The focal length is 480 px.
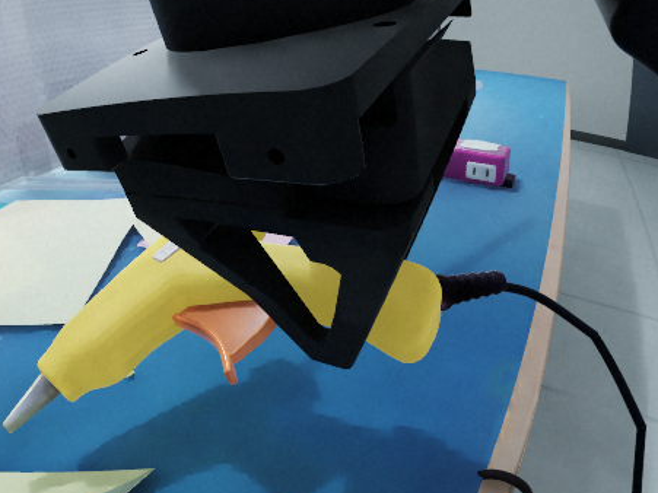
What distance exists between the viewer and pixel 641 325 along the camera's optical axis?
153.1cm

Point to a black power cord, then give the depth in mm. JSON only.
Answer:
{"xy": [626, 397], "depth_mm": 140}

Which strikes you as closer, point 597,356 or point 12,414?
point 12,414

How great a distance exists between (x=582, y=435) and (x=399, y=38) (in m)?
1.320

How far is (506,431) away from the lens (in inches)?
6.82

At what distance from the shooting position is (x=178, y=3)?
0.252 feet

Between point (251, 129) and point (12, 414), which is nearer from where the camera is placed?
point (251, 129)

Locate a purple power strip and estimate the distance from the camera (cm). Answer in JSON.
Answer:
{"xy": [492, 156], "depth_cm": 42.9}

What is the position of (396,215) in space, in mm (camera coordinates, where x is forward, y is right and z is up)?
(81, 11, 5)

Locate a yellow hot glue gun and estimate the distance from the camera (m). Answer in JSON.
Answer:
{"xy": [169, 277], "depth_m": 0.159}

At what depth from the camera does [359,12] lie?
0.078 meters

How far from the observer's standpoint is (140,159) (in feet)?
0.308

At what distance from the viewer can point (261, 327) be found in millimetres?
147

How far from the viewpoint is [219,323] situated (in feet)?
0.497

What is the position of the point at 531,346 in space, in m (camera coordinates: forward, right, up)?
(0.223, 0.102, -0.047)

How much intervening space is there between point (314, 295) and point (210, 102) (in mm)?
96

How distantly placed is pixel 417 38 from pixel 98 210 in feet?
1.241

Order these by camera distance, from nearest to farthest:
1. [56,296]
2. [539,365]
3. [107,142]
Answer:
[107,142]
[539,365]
[56,296]

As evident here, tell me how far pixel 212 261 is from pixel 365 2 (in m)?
0.072

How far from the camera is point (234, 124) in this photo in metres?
0.060
